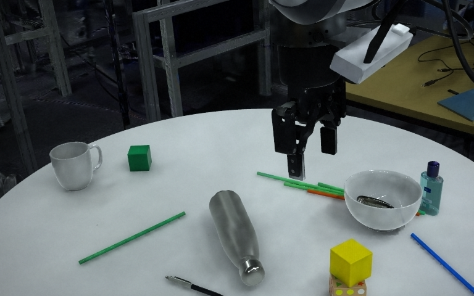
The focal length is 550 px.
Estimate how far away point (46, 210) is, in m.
1.26
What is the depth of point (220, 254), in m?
1.09
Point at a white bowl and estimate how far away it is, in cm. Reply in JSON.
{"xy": [380, 221], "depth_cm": 106.7}
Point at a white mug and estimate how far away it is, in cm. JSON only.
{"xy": [69, 169], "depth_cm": 128.7}
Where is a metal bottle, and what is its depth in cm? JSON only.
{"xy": [228, 226], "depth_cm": 105.8}
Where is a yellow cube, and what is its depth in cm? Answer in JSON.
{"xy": [347, 267], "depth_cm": 89.2}
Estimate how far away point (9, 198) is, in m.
1.32
